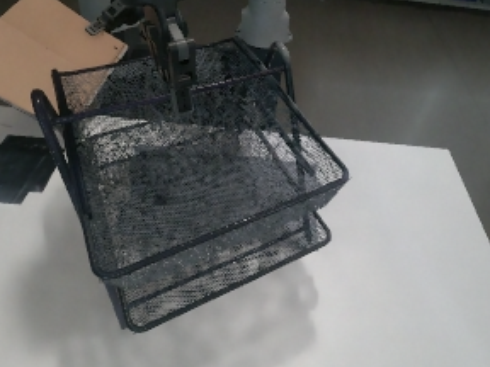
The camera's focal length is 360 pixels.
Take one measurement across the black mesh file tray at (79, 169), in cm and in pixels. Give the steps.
True size ≈ 27.5 cm
Edges: (76, 211), (297, 107)
Size in the image = sqrt((297 - 76)^2 + (211 - 107)^2) = 244 px
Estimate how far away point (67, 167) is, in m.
0.377
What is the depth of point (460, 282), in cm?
55.4
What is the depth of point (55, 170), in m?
0.638
